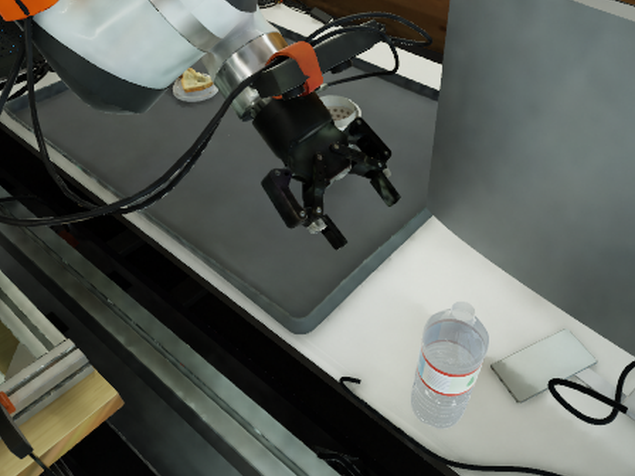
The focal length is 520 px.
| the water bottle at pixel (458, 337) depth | 18.7 inches |
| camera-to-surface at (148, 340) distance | 34.1 inches |
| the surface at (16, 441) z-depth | 21.6 inches |
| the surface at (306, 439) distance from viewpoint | 34.8 inches |
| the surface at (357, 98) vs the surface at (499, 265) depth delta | 18.3 inches |
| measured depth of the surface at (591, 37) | 15.3 inches |
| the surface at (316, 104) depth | 20.9 inches |
